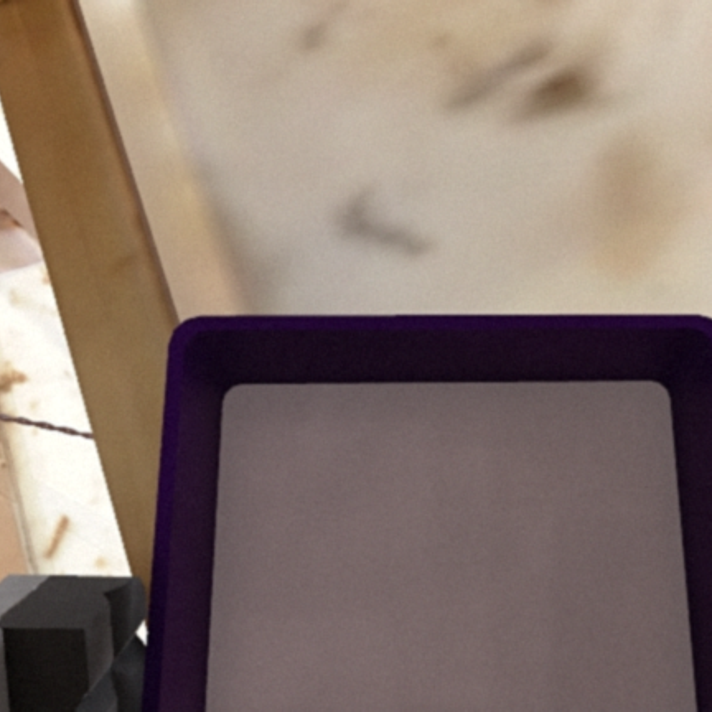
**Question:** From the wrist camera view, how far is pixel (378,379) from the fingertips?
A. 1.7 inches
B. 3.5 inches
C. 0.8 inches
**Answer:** A. 1.7 inches

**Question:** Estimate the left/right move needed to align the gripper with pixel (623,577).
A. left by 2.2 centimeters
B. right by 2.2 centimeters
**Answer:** B. right by 2.2 centimeters

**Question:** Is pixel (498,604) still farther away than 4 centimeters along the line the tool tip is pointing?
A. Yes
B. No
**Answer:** B. No

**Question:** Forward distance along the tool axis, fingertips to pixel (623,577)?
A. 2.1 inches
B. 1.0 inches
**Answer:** B. 1.0 inches

